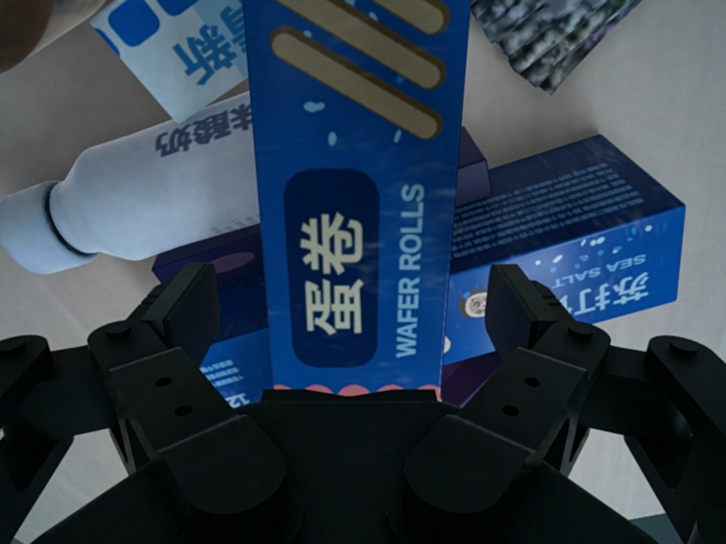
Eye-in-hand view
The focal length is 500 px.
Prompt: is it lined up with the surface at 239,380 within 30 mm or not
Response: no

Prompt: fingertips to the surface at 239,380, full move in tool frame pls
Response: left 49 mm / down 61 mm / forward 37 mm

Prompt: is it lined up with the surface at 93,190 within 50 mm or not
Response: no

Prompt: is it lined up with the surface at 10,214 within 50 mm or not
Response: no

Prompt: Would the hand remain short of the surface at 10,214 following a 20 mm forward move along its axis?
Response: yes

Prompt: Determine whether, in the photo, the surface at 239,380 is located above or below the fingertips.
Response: below

